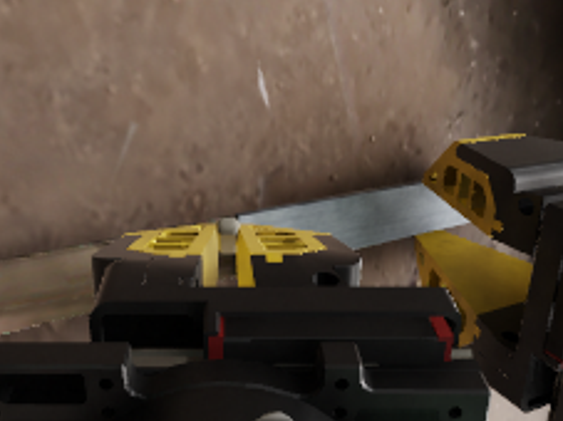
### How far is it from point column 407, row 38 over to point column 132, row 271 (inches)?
6.7 inches

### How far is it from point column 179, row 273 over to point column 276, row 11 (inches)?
4.7 inches

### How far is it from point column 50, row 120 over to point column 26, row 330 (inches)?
2.7 inches

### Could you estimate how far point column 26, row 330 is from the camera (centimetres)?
20.4 centimetres

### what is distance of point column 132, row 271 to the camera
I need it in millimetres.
133 millimetres

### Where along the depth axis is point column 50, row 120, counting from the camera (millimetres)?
186 millimetres

